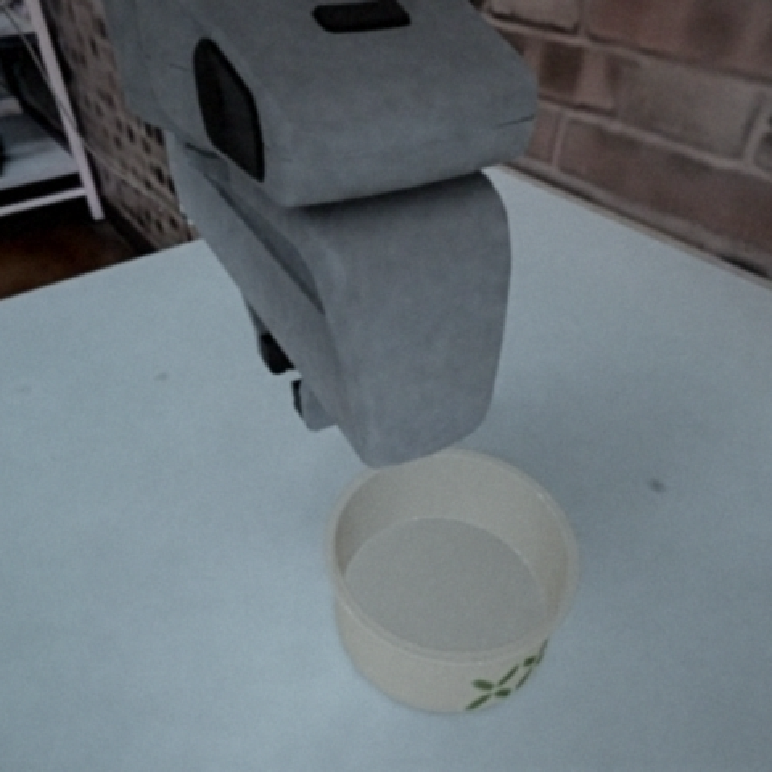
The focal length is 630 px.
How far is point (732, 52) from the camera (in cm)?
48.0
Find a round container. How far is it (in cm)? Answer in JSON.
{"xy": [447, 531], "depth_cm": 32.5}
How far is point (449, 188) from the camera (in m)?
0.15
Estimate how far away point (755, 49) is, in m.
0.47
